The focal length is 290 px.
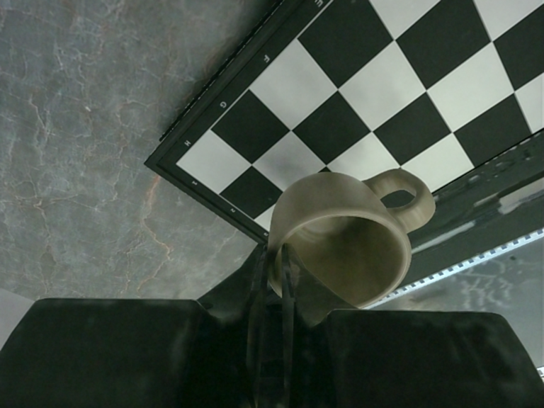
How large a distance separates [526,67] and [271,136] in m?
0.143

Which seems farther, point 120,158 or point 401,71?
point 120,158

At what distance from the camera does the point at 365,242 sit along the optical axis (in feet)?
0.557

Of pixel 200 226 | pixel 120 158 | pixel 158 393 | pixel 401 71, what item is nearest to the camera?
pixel 158 393

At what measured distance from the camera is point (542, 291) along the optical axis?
347 millimetres

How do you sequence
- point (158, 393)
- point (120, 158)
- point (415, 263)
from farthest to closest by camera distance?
point (415, 263), point (120, 158), point (158, 393)

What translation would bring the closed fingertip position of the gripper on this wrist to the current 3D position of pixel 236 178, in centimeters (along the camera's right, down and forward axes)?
(-2.6, -3.6, 6.0)

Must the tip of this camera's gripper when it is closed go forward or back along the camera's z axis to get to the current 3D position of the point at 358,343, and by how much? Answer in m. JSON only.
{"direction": "back", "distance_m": 0.112}

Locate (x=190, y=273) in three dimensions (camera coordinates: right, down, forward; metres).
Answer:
(-0.093, 0.079, 0.331)

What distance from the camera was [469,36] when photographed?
0.484 feet

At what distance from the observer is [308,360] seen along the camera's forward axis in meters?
0.052

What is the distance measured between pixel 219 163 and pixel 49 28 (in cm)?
13.1

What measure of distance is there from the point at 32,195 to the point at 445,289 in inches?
17.42

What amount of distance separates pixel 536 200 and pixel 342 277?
221mm

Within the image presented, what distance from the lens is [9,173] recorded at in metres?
0.246

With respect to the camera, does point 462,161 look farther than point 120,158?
No

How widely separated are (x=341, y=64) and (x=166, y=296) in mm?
325

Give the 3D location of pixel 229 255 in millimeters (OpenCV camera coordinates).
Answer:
(-45, 55, 311)

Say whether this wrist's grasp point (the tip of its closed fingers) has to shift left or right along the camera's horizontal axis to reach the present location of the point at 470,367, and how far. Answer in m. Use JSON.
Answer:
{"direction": "right", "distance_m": 0.019}

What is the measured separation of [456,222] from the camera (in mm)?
276

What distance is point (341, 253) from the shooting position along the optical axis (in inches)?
7.05

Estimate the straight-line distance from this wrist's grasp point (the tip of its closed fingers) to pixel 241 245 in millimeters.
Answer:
165

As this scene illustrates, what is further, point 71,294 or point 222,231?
point 71,294

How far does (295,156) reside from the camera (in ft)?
0.627

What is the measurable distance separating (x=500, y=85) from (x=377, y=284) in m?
0.131

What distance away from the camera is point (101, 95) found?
205 millimetres

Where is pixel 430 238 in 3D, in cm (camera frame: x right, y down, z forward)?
(15.7, 3.4, 29.0)
